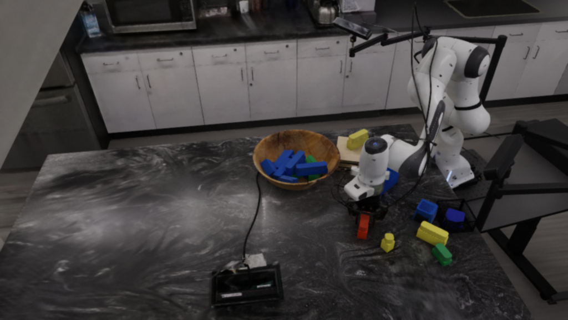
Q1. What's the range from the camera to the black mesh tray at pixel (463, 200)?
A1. Approx. 1.49 meters

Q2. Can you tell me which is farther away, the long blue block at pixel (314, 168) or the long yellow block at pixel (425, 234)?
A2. The long blue block

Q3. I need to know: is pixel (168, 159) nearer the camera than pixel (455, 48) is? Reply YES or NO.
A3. NO

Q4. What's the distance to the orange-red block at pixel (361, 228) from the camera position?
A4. Approx. 1.40 meters

